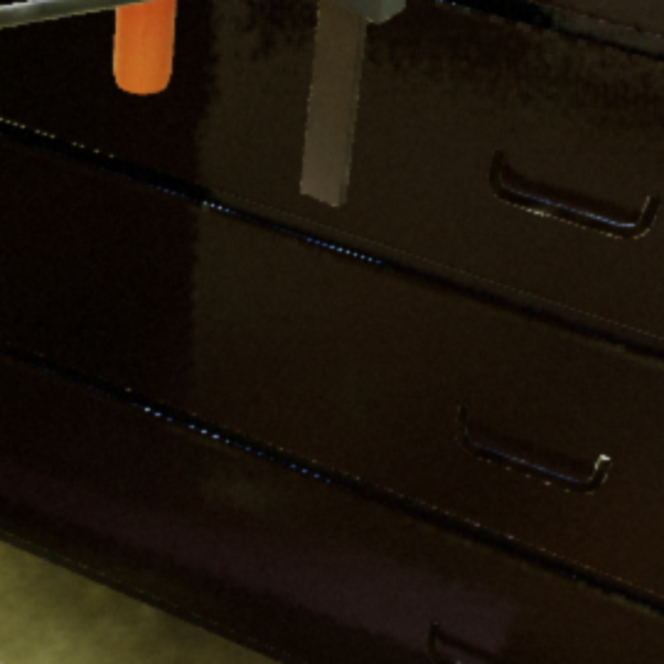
The range from the camera to the point at <94, 566> is 112 centimetres.
Measured from the camera, the closer of the point at <394, 202> and the point at <153, 426> is the point at <394, 202>.
The distance of the point at <301, 480> from the point at <576, 517> is about 18 centimetres.
